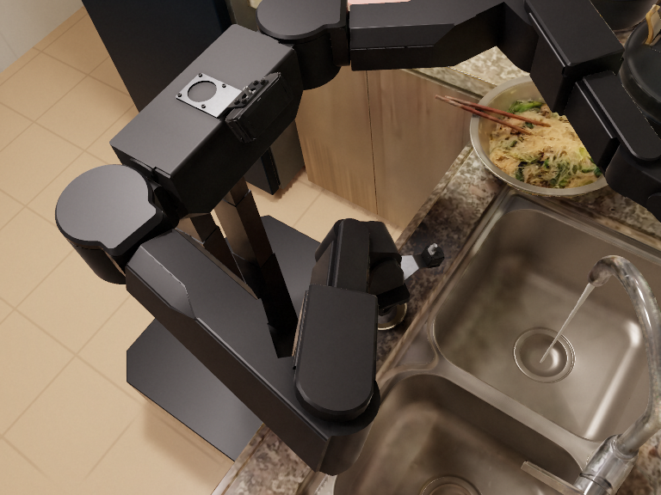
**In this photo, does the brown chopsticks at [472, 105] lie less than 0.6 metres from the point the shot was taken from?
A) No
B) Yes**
A) No

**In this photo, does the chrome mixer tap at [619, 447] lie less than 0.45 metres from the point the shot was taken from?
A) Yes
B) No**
B) No

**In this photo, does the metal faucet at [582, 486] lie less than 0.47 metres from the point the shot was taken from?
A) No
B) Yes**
A) No

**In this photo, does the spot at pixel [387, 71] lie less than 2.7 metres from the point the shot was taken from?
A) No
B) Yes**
B) Yes

